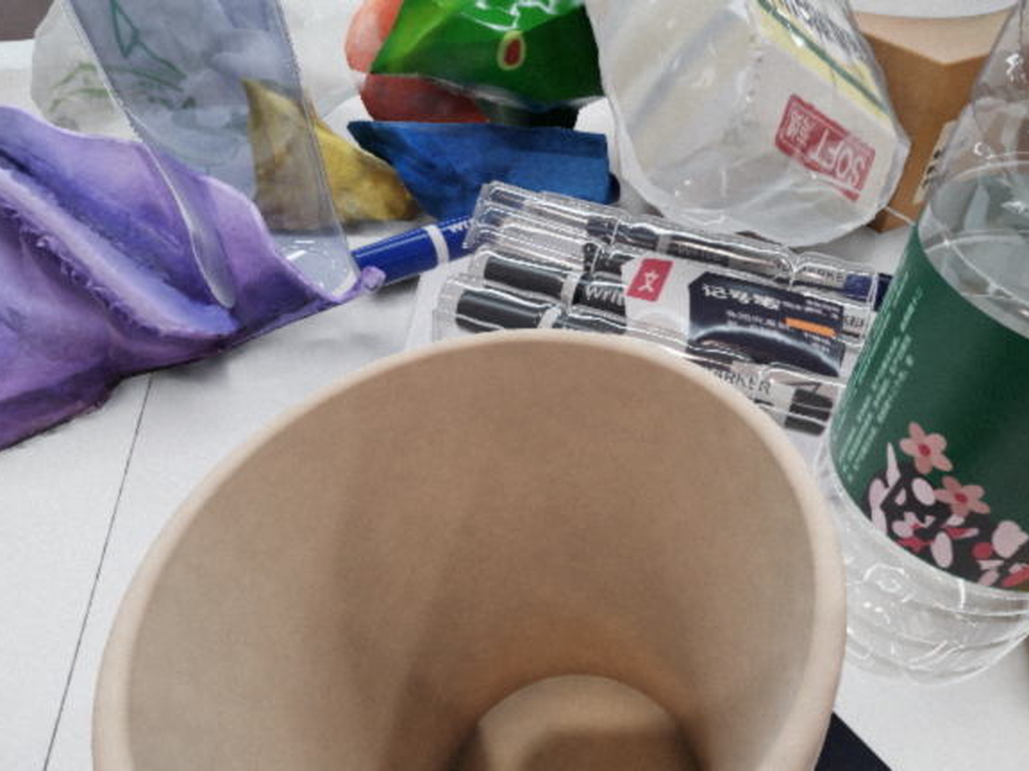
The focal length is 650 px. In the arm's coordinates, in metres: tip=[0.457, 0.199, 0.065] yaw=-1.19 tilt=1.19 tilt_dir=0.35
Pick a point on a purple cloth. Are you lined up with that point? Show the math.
Purple cloth: pixel (24, 347)
Spot straight below the gripper: (549, 738)
Gap right in the image ~ -0.201 m
Gap up in the image ~ 0.147 m
Image right, in the arm's axes = (cos(yaw), sin(yaw)) = (cos(-1.19), sin(-1.19)) = (0.372, -0.928)
Image up, in the arm's axes = (-sin(yaw), cos(yaw)) = (0.928, 0.372)
Move = gap right * image right + gap up * image up = -0.201 * (0.372, -0.928) + 0.147 * (0.928, 0.372) = (0.062, 0.241) m
Target = tip + move = (0.457, 0.199) + (0.062, 0.241) = (0.519, 0.440) m
Length of the move = sqrt(0.062**2 + 0.241**2) = 0.249 m
Lined up (within 0.02 m)? 0.249 >= 0.02, so no
